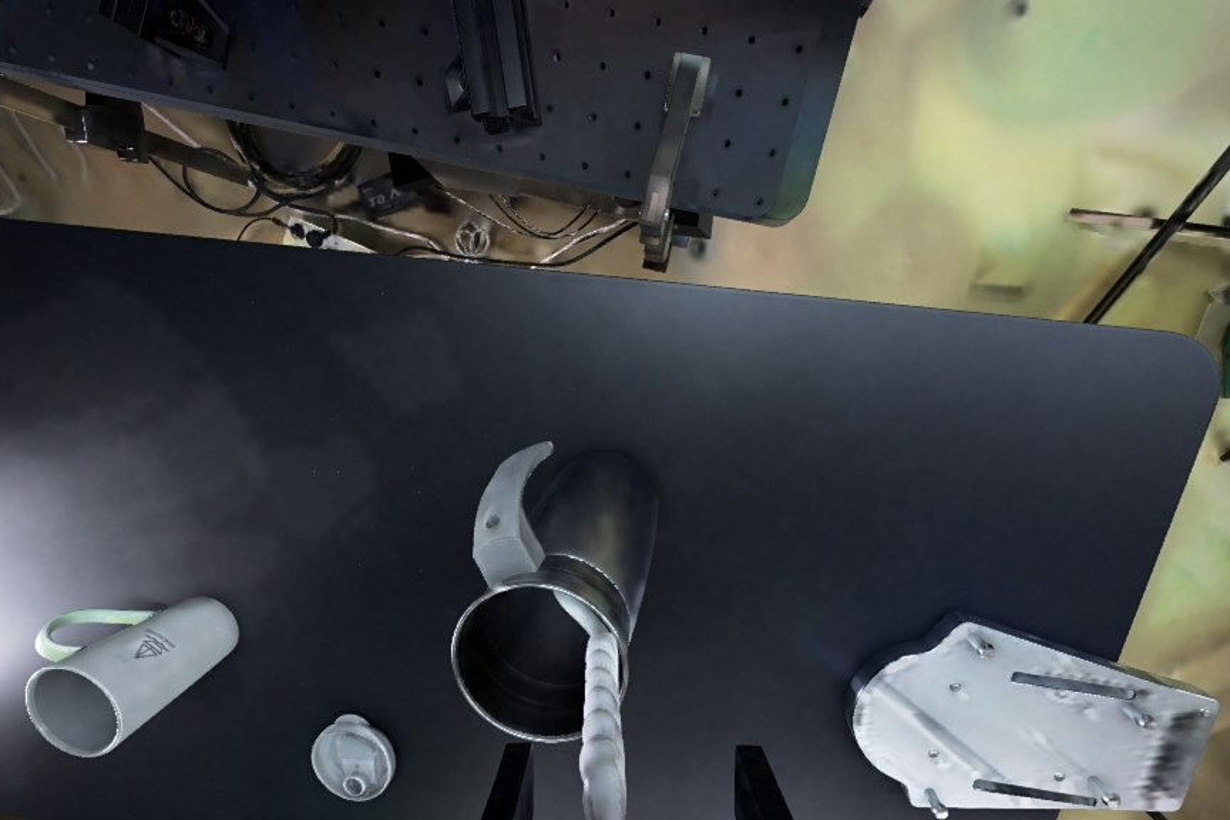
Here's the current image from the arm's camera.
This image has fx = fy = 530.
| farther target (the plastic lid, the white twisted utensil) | The plastic lid. |
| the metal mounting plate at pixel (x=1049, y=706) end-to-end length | 29.2cm. |
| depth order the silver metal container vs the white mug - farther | The white mug. |
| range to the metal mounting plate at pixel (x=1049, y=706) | 44.1cm. |
